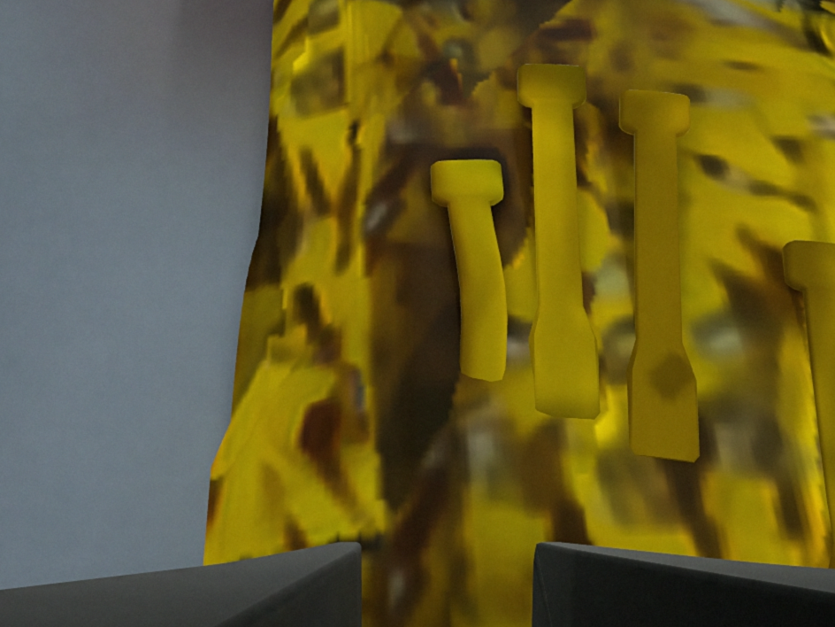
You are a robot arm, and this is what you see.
sideways and up-down TCP shift to the yellow flat cable near <562, 357>: right: 1.8 cm, up: 1.8 cm
lateral move to align with the spot at <270, 178>: left: 2.6 cm
the spot at <270, 178> along-axis offset from fingertips: 7.3 cm
range to the yellow flat cable near <562, 357>: 11.6 cm
lateral gap from the jaws to the spot at <743, 70>: right: 5.8 cm
